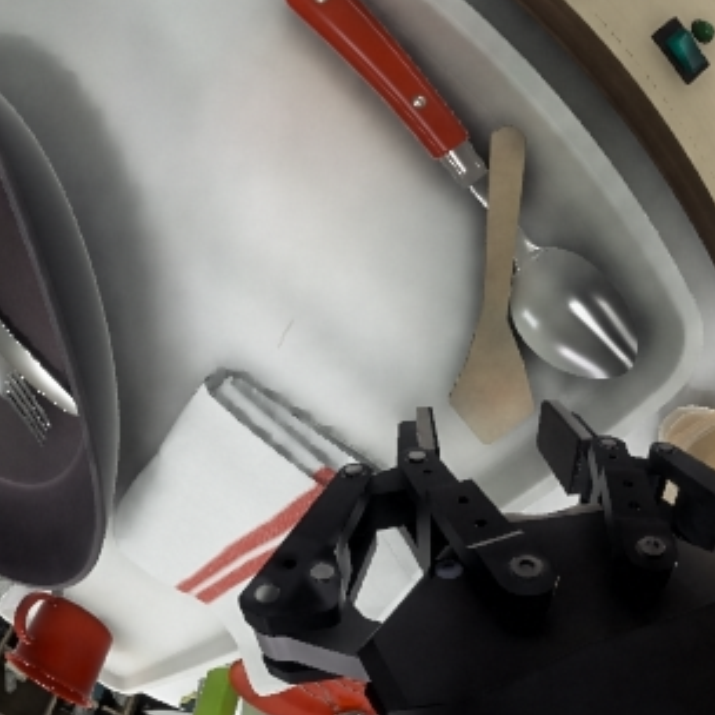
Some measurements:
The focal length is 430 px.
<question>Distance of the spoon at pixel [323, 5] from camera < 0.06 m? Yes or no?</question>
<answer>No</answer>
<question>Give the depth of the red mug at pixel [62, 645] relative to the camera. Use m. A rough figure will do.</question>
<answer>0.25</answer>
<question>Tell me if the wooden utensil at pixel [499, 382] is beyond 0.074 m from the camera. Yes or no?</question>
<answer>Yes</answer>
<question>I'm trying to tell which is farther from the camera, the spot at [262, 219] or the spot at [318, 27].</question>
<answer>spot at [262, 219]</answer>
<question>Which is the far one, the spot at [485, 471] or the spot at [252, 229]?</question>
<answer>spot at [485, 471]</answer>
